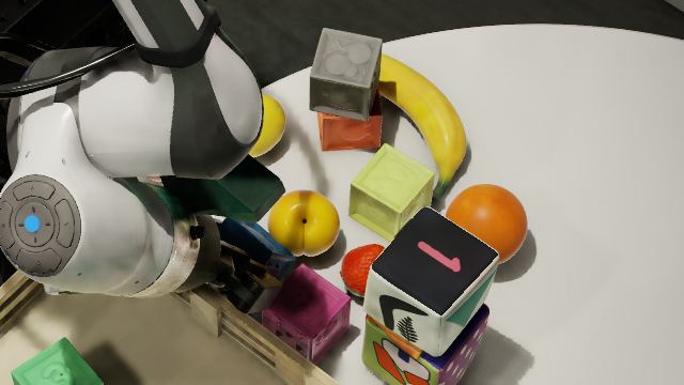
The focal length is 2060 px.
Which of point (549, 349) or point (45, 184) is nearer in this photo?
point (45, 184)

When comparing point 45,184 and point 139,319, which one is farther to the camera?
point 139,319

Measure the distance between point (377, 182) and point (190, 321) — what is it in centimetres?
20.2

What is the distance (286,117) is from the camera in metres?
1.893

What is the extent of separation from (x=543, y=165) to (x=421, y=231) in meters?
0.265

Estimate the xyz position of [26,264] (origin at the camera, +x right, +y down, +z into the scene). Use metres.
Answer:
(-0.221, 0.051, 1.445)

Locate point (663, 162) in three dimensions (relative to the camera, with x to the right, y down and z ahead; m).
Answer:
(0.292, -0.028, 1.879)

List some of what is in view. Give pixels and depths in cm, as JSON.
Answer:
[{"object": "orange block", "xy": [370, 136], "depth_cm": 186.6}, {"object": "gray block", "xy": [340, 62], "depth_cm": 179.5}, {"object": "yellow banana", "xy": [451, 136], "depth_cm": 184.3}, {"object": "printed cube", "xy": [455, 277], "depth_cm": 162.4}, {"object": "green block", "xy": [386, 184], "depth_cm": 179.5}, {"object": "yellow-orange fruit", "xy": [299, 213], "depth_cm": 177.3}]

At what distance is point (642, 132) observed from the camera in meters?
1.896

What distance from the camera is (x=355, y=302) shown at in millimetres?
1792

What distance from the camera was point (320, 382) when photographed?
5.544 feet

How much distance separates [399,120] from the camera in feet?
6.218

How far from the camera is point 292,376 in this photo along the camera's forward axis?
1725 millimetres

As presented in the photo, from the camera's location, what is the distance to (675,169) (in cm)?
187.5

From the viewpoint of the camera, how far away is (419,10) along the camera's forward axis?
288.7cm

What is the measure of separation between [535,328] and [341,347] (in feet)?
0.556

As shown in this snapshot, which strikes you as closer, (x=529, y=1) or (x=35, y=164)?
(x=35, y=164)

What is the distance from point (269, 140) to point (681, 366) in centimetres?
41.1
